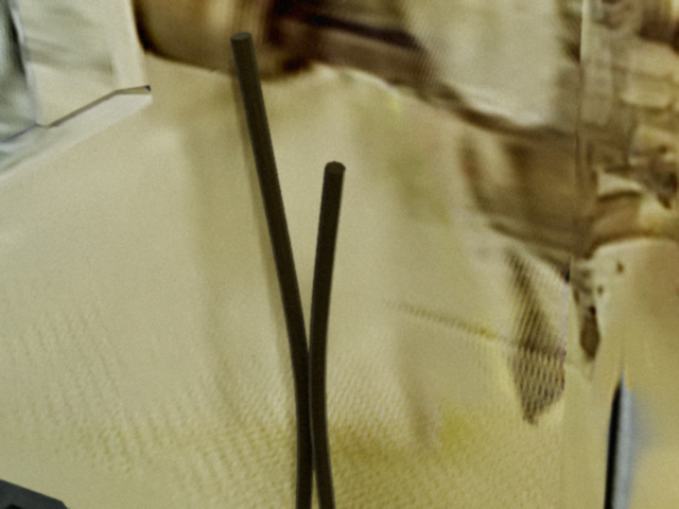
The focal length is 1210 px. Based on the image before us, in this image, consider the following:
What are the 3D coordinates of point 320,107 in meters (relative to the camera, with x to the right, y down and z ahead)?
(-0.013, -0.099, 0.819)

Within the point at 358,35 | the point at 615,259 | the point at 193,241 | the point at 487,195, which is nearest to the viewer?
the point at 193,241

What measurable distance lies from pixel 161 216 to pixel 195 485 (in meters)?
0.217

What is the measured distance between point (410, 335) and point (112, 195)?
1.250ft

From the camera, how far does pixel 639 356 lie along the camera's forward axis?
1.211 m

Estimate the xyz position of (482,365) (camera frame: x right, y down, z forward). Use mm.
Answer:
(133, 104, 1133)

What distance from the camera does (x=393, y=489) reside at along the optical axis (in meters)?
1.077

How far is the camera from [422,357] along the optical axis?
1041 mm

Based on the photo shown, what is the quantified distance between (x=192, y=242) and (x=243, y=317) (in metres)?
0.087

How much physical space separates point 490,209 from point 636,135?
15.6cm

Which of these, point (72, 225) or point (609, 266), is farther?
point (609, 266)

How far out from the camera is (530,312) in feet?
3.865

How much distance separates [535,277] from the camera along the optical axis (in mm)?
1160

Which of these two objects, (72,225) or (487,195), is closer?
(72,225)

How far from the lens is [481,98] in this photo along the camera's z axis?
976 mm

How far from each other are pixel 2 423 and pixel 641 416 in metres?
0.756

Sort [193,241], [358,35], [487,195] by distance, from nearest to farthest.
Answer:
[193,241] < [358,35] < [487,195]

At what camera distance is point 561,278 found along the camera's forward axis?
3.962 ft

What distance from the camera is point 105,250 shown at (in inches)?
27.81

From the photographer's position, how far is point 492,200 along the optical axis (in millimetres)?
1047

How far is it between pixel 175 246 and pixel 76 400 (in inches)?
4.36

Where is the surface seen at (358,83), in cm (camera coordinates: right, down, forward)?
(1.3, -11.9, 84.3)
